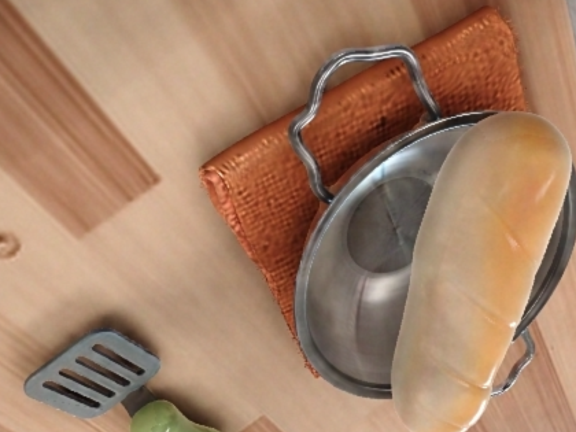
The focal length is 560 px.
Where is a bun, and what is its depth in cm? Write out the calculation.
Location: (497, 191)
Endpoints: (412, 252), (529, 294)
Size in pixels = √((529 − 412)² + (294 − 252)²) = 124 px
Actual size ≈ 3.1 cm
Distance from the camera = focal length × actual size / size in pixels = 560 × 3.1 / 124 = 14.0 cm
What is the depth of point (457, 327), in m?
0.145
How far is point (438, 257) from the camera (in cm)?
14.1
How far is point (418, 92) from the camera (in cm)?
13.7
